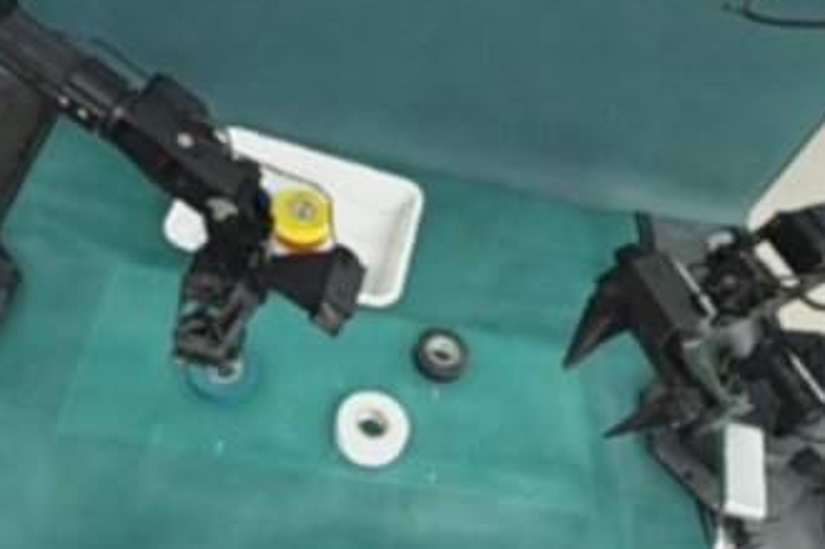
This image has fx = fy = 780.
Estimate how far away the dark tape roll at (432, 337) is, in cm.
90.8
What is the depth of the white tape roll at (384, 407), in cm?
84.2
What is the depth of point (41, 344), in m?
0.83
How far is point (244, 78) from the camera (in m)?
1.08
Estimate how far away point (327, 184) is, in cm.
108.0
